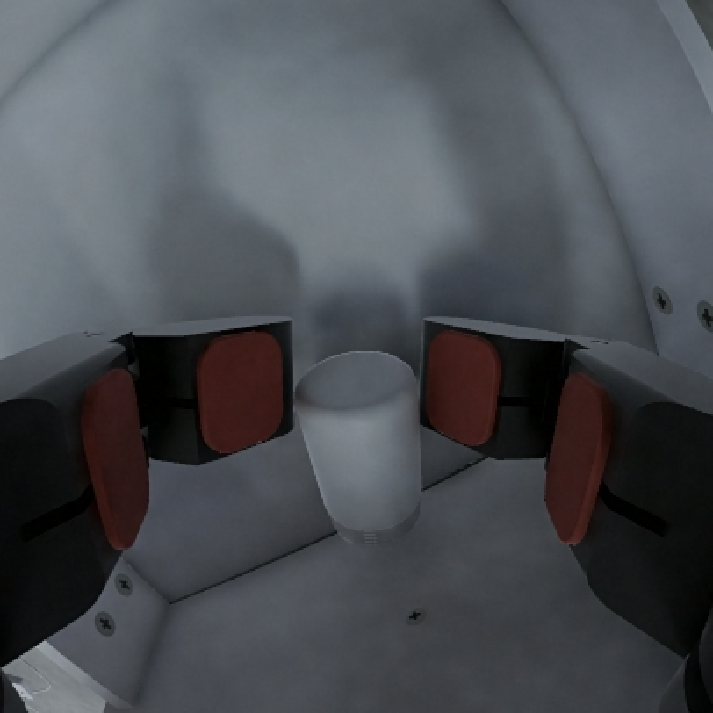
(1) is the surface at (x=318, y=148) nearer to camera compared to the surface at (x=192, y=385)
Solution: no
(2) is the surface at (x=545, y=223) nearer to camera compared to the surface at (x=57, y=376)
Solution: no
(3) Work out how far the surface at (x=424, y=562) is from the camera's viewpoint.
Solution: 0.157 metres
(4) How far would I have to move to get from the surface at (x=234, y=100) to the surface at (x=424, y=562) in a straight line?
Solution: 0.202 metres
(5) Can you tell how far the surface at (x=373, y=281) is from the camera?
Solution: 0.174 metres
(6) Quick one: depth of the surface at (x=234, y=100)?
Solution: 0.150 metres
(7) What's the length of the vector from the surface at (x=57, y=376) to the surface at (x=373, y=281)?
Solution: 0.131 metres
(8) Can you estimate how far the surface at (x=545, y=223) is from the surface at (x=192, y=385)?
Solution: 0.152 metres
